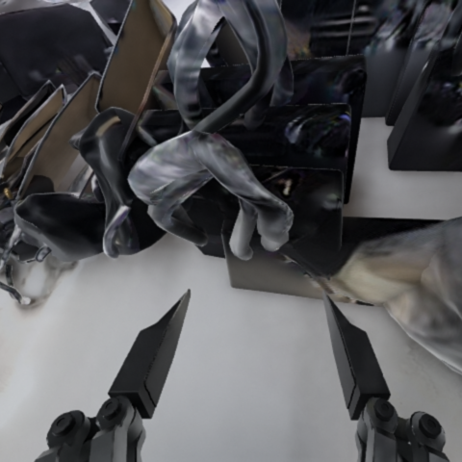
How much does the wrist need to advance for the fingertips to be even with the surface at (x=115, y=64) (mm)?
239 millimeters
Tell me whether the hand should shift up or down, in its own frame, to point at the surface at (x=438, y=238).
down
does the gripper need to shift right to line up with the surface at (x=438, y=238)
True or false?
true
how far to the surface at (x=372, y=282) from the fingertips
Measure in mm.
192 millimeters
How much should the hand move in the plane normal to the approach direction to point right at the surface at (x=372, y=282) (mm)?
right: 128 millimeters, down: 93 millimeters
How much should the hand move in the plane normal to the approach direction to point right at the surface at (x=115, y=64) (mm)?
left: 171 millimeters, up: 126 millimeters
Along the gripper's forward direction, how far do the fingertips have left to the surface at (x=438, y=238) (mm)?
84 millimeters
